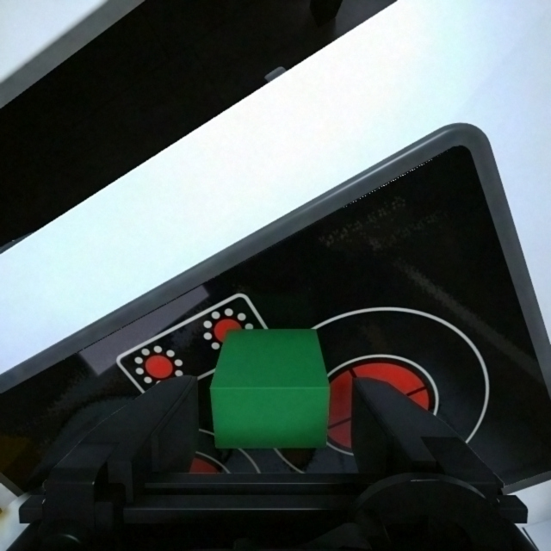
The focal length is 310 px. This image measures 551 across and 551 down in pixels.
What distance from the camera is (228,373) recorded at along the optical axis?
0.106 metres

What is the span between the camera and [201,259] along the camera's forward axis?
0.128 m

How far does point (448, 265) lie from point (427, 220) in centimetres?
2.1

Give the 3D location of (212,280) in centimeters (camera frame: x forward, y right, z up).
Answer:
(12.7, -2.6, -0.2)

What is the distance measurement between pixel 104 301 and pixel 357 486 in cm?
11.8

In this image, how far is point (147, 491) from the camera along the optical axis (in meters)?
0.068

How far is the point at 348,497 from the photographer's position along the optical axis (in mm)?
63

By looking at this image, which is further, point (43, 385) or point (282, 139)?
point (43, 385)

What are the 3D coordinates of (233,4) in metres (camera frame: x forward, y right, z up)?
(0.547, -0.073, 0.473)

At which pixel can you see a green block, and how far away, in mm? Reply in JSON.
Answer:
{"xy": [281, 375], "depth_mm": 105}

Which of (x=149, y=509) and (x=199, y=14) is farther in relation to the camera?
(x=199, y=14)

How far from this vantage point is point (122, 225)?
123 millimetres

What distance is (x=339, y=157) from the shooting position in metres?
0.115

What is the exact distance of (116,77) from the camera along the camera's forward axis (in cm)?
58.5

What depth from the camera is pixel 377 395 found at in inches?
3.59

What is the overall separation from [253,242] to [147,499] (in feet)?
0.276

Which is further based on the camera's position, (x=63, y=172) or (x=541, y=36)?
(x=63, y=172)

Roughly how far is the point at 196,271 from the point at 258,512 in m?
0.085
